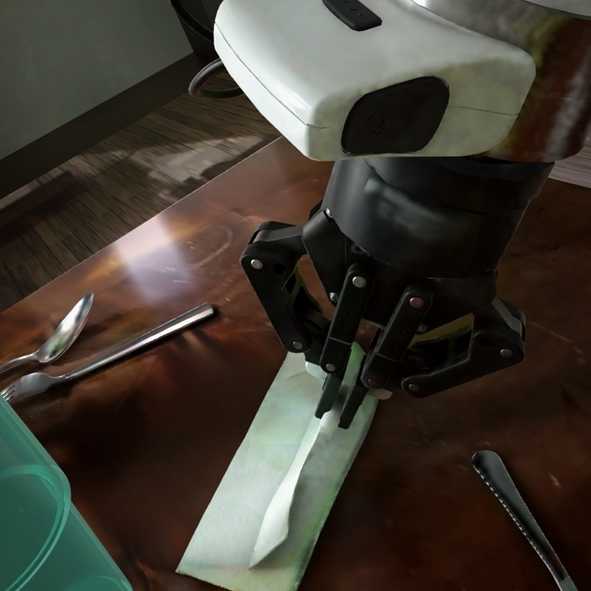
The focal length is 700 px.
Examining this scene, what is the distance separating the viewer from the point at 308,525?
339 mm

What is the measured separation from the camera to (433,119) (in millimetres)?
193

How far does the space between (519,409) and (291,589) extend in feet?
0.47

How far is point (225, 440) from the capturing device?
1.356ft

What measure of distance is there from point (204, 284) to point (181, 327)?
0.06 metres

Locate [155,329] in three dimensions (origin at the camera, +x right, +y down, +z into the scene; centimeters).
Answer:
(-10.6, 2.6, 53.0)

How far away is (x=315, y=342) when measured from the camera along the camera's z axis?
328mm

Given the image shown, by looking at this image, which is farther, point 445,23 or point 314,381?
point 314,381

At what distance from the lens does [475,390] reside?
14.74 inches

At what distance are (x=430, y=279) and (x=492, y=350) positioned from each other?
0.139ft

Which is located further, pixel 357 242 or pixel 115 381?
pixel 115 381

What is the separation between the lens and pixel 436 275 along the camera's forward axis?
10.00 inches

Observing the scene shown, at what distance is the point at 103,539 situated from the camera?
38.6 cm

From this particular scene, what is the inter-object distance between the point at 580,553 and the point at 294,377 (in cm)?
19.4

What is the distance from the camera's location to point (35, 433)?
0.49 metres

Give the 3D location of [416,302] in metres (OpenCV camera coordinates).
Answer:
(0.050, 0.003, 0.286)

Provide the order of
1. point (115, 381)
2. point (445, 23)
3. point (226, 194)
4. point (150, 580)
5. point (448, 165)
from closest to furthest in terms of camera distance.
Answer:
point (445, 23) < point (448, 165) < point (150, 580) < point (115, 381) < point (226, 194)
